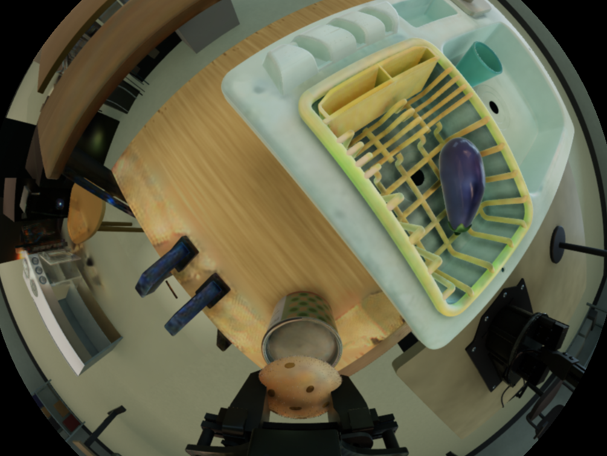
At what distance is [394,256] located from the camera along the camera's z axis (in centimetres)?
12.6

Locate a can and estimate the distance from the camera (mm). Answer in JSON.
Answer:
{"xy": [301, 303], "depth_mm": 178}

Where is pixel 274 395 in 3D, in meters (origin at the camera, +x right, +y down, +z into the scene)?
(-0.016, 0.093, 0.096)

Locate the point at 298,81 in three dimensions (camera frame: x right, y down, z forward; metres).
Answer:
(-0.003, -0.091, 0.115)

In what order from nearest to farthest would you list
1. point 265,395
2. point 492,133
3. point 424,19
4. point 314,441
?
point 314,441 < point 265,395 < point 492,133 < point 424,19

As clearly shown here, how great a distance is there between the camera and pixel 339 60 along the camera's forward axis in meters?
0.115

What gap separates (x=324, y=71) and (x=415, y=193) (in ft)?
0.390

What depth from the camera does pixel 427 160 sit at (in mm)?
163

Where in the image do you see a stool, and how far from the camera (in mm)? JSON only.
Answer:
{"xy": [83, 221], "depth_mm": 518}

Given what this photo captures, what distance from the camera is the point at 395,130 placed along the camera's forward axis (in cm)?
17.1

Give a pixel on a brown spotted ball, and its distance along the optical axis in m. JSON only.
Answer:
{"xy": [292, 384], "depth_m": 0.095}

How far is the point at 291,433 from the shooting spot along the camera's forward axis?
0.047 metres

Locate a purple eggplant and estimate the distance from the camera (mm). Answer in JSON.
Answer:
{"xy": [462, 190], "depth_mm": 132}

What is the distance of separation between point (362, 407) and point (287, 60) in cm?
19.1

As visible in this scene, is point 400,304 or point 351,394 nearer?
point 351,394

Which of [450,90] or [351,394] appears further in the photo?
[450,90]

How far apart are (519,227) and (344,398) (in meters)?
0.187

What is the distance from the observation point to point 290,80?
111 mm

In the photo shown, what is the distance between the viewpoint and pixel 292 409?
3.67 inches

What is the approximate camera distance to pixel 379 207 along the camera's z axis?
11.6cm

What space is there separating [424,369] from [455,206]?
10.01 inches

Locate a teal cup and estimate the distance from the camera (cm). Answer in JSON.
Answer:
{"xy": [472, 65], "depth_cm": 12.9}

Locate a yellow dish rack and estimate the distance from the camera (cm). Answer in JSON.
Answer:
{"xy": [383, 92], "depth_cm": 11.7}
